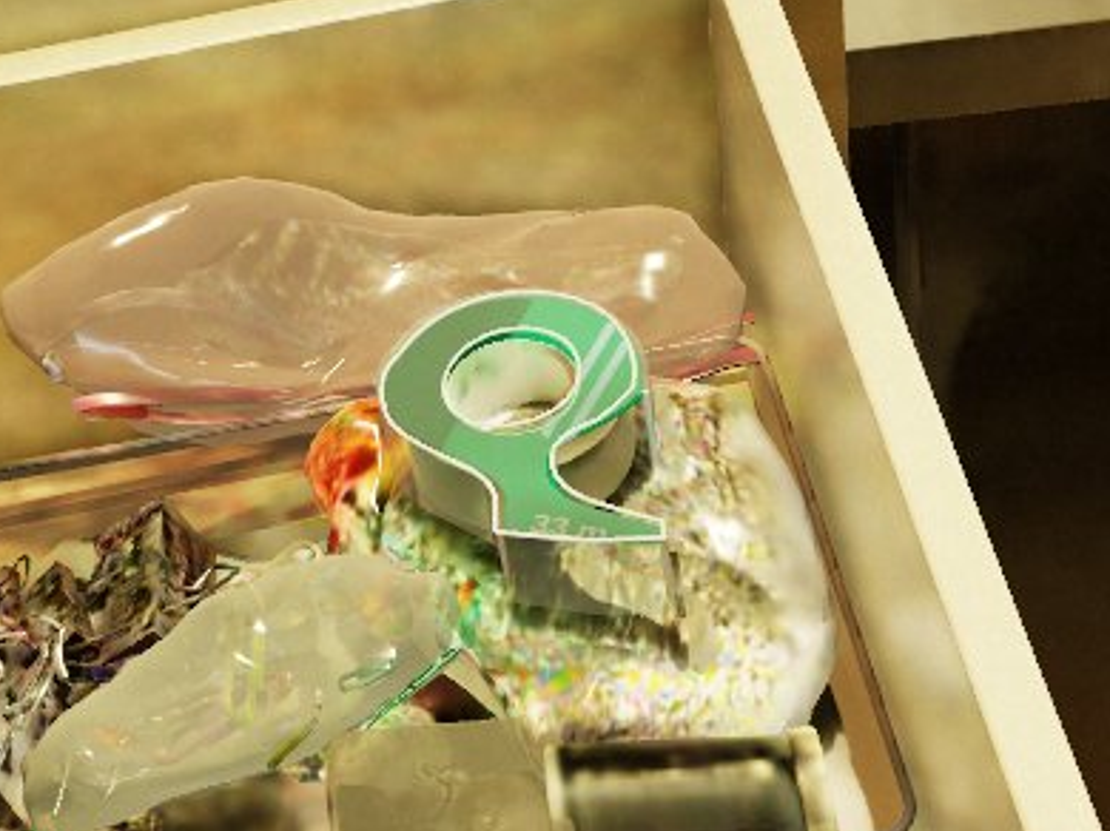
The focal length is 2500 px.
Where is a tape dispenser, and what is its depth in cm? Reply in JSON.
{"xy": [567, 345], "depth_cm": 58.6}
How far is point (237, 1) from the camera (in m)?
0.623
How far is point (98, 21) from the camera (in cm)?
62.4
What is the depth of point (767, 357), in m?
0.618
